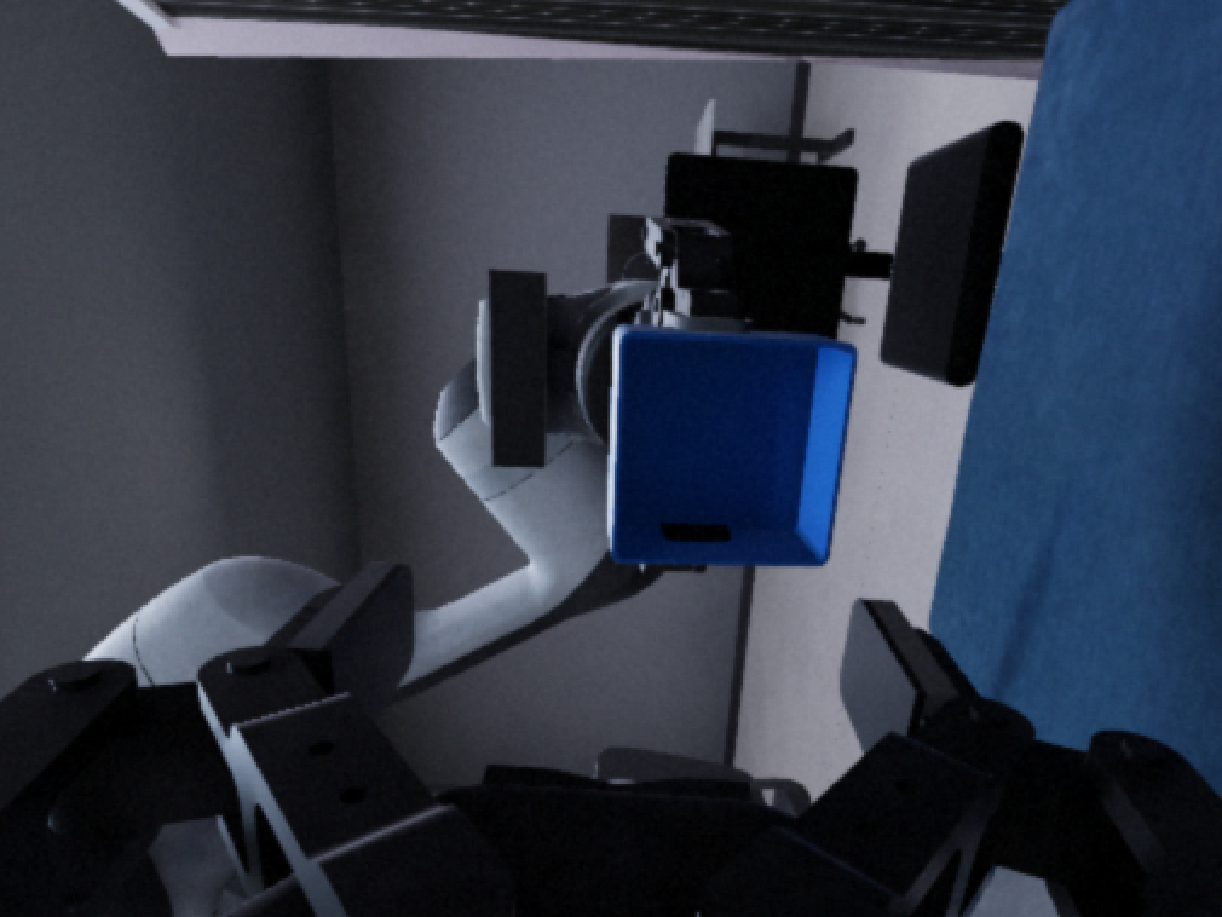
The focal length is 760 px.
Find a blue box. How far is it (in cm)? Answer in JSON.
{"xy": [761, 475], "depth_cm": 24.6}
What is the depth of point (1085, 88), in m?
0.605
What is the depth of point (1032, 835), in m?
0.102
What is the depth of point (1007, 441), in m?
0.700
